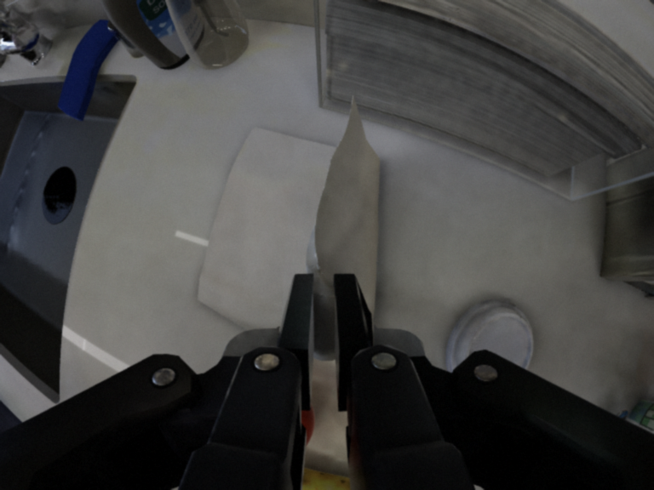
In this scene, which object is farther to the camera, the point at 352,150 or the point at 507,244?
the point at 507,244

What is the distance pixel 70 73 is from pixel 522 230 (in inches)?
21.85

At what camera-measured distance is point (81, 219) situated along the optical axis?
0.419 metres

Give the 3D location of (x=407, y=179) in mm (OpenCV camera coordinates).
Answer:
(68, -56, 251)

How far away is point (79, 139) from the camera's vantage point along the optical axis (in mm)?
431

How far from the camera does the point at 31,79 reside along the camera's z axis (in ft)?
0.900

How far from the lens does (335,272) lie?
128 millimetres

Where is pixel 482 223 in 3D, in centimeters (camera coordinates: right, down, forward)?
(13.8, -1.9, 24.8)

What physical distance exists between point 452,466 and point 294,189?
0.234 meters

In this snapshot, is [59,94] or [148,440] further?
[59,94]

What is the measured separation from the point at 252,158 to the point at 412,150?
139 millimetres

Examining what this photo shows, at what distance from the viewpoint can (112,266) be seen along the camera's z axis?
246 mm

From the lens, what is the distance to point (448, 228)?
0.813 ft

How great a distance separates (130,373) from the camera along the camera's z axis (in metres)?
0.045

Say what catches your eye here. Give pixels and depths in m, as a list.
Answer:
- clear paper towel holder (601,148): 0.151 m
- blue sponge (74,80): 0.252 m

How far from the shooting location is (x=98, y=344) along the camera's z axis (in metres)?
0.241

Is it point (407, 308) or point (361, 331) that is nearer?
point (361, 331)

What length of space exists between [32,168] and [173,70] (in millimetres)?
497
